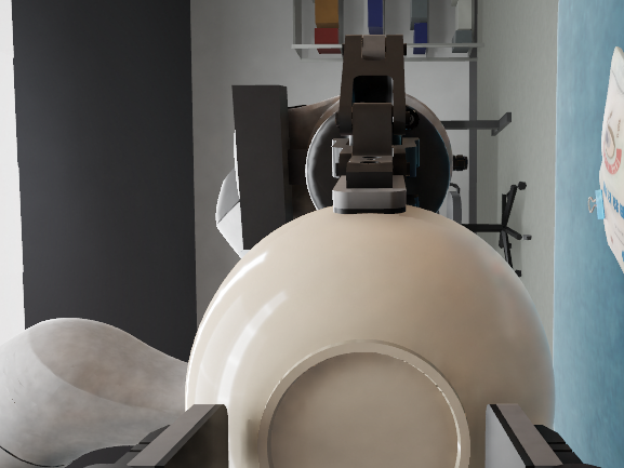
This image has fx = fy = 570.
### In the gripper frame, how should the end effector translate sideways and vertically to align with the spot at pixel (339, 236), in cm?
Left by 0.6 centimetres / up by 4.9 centimetres.

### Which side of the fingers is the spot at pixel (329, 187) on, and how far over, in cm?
Left by 2.3 centimetres.

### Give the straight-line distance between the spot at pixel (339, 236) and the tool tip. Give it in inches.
2.1 inches.

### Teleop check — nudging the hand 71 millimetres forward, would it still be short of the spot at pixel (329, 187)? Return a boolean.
True

